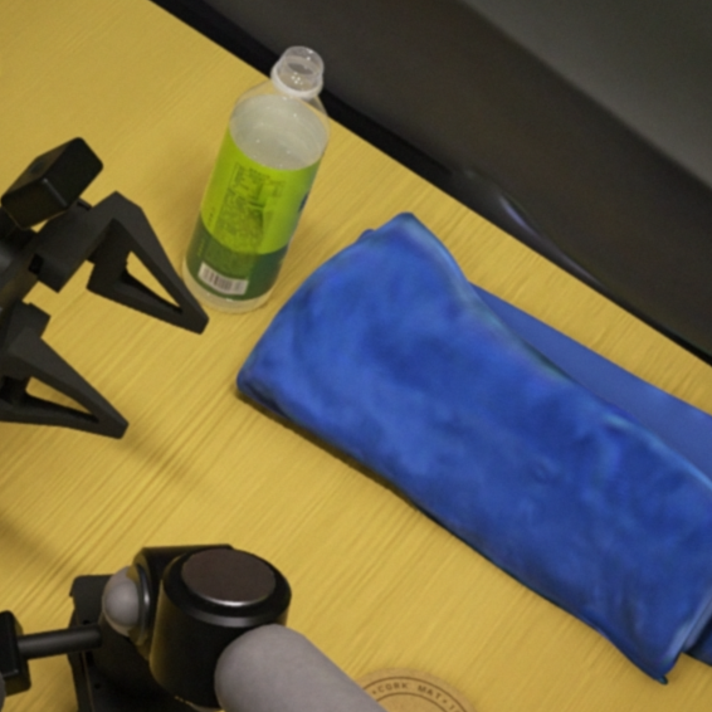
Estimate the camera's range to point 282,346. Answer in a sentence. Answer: The z-distance from the camera to point 282,346 is 1.73 metres.
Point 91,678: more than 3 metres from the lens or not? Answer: No
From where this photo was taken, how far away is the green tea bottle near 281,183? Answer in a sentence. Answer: The range from the camera to the green tea bottle near 281,183 is 1.68 metres.
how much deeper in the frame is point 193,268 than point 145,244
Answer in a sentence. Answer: With point 145,244 set to zero depth, point 193,268 sits at 0.27 metres.
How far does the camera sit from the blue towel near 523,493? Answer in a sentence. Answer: The blue towel near 523,493 lies at roughly 1.72 metres from the camera.
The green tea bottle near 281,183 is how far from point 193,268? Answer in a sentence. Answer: The distance separating point 193,268 and the green tea bottle near 281,183 is roughly 0.12 metres.
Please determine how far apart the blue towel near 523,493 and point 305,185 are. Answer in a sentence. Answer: Taking depth into account, the blue towel near 523,493 and point 305,185 are 0.24 metres apart.
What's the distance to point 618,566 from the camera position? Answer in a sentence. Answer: The distance between the lens and point 618,566 is 1.69 metres.
